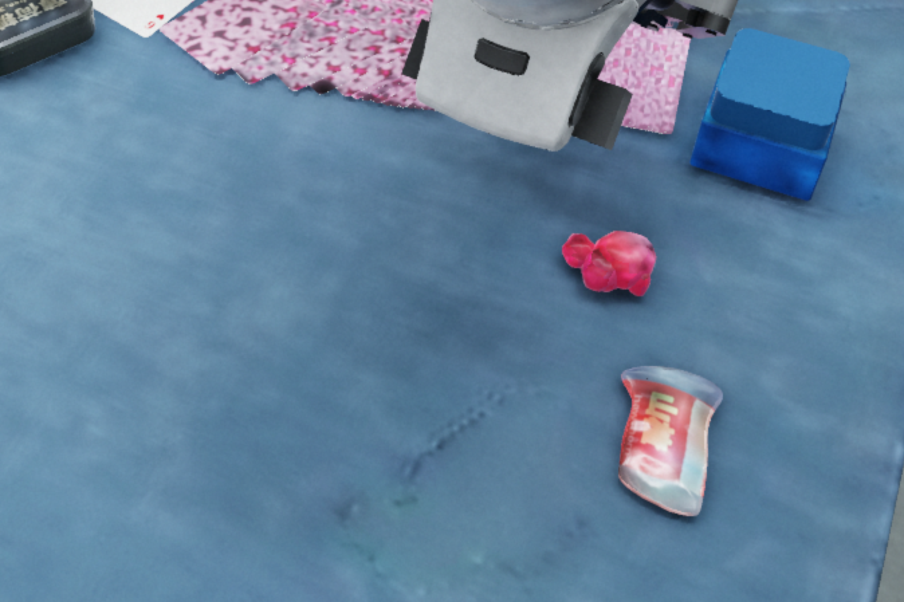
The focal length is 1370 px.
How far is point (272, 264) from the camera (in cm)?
68.5
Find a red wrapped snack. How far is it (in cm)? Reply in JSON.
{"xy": [669, 471], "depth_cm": 59.0}
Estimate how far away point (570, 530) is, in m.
0.581
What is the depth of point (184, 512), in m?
0.591
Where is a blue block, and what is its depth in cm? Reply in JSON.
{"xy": [751, 129], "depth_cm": 69.2}
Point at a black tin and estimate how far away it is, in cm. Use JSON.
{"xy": [39, 12], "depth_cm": 78.6}
